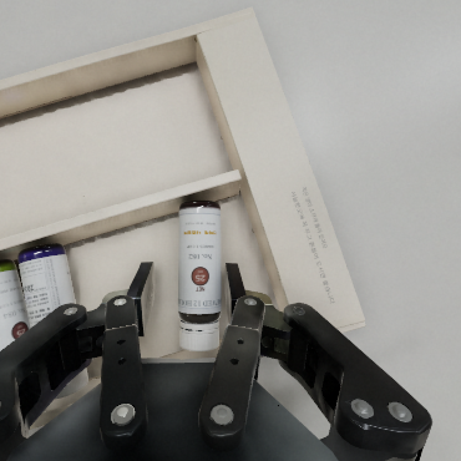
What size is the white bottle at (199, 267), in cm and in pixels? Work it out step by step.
True span ≈ 6.3 cm
Opposite edges: (199, 200), (199, 323)
Span in the image = 323 − 200 = 123 px
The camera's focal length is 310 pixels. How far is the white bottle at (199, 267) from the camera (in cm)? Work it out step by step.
Depth = focal length × true span / span in the image = 310 × 6.3 / 123 = 15.9 cm
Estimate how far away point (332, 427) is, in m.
0.087
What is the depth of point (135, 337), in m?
0.104
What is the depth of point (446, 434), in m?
0.175
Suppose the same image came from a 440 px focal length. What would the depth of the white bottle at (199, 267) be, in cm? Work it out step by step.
Depth = focal length × true span / span in the image = 440 × 6.3 / 123 = 22.5 cm
